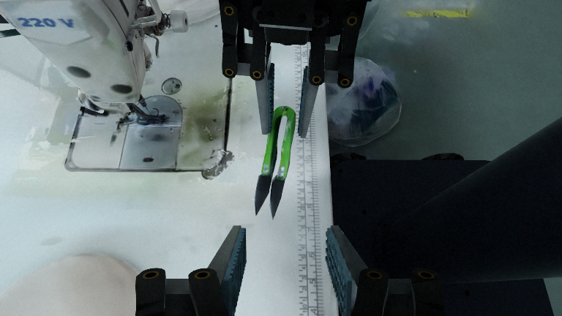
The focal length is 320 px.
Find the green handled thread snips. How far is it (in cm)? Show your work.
Pixel: (263, 182)
Opposite edges: (263, 159), (289, 165)
Size in the image = sqrt((289 - 263)^2 + (165 - 159)^2) = 27 px
True size ≈ 2.3 cm
Distance from the camera = focal length * true size / size in the image = 320 * 2.3 / 27 = 27.3 cm
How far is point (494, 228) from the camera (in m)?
0.37
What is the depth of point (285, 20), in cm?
16.5
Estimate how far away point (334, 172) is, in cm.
86.2
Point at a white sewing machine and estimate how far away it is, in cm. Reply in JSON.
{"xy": [110, 52], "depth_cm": 25.1}
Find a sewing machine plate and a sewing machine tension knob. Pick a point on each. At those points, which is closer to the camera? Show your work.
Sewing machine plate: at (149, 143), depth ≈ 38.5 cm
Sewing machine tension knob: at (183, 25), depth ≈ 29.1 cm
Compare the depths: 29.1 < 38.5
Closer to the camera: sewing machine tension knob
